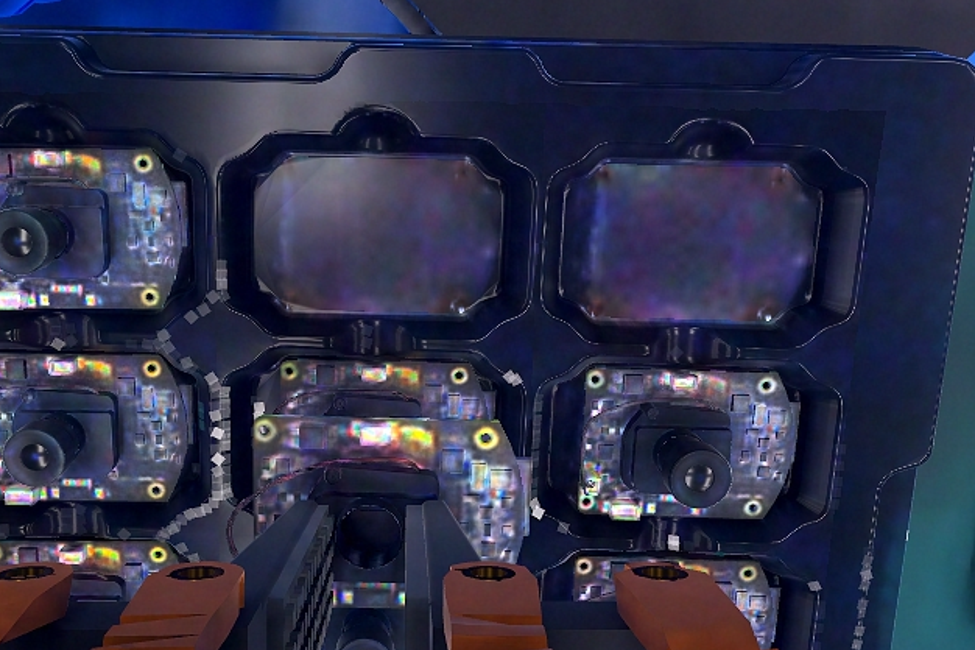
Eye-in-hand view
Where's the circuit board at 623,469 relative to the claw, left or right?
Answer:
right
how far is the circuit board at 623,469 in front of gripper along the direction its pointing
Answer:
5.8 centimeters
